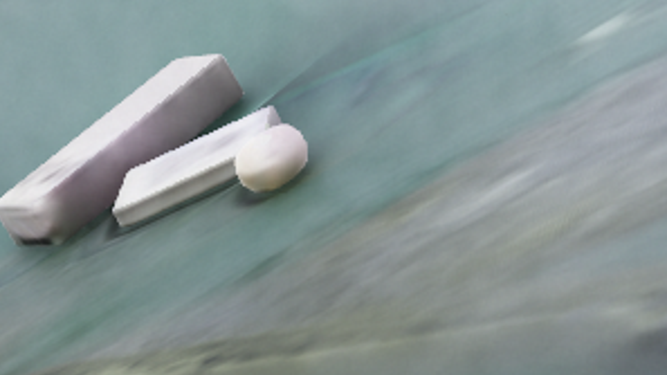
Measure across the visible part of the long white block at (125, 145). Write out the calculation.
True size ≈ 18.6 cm
Endpoints: (11, 237), (229, 63)
Size in the image = √((229 − 11)² + (237 − 63)²) = 279 px
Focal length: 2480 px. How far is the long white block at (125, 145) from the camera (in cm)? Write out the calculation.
Depth = focal length × true size / size in the image = 2480 × 18.6 / 279 = 165.3 cm
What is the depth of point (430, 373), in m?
1.140
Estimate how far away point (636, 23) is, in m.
1.397
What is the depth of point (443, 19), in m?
1.581
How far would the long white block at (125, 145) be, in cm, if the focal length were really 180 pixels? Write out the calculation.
Depth = focal length × true size / size in the image = 180 × 18.6 / 279 = 12.0 cm
